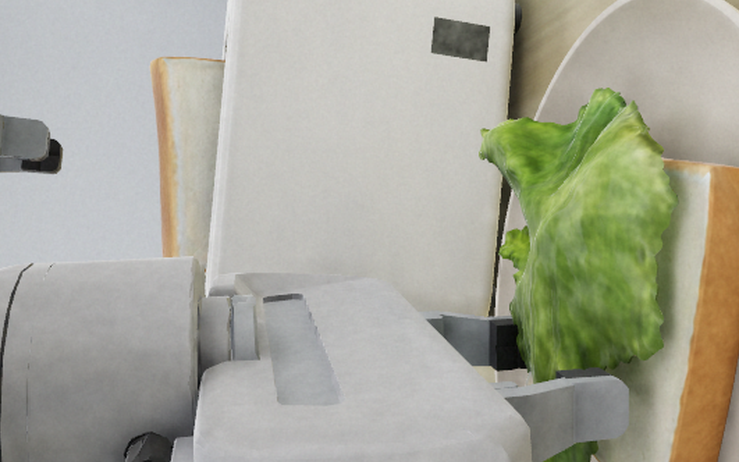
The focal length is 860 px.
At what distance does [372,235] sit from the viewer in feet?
1.449

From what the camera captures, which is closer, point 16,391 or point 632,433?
point 16,391

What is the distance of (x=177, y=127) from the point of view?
0.448 m

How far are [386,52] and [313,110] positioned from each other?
0.158 feet

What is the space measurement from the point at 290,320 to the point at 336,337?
0.137ft

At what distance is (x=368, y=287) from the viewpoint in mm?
352

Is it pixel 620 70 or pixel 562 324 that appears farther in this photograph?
pixel 620 70

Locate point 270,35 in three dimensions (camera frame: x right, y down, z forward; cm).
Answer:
(-4.7, -9.5, 43.1)

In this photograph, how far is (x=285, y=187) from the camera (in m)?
0.433

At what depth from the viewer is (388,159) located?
443mm

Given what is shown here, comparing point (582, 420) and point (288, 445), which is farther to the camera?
point (582, 420)

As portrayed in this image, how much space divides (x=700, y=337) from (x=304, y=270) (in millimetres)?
231

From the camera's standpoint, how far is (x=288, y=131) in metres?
0.433

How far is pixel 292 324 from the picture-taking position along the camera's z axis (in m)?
0.304

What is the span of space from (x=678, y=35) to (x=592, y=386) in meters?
0.126

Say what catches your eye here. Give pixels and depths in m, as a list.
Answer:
- green lettuce (587, 182): 0.252 m

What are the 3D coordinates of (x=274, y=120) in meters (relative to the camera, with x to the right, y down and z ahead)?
(-0.045, -0.054, 0.432)

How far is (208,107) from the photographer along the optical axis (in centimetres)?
45.6
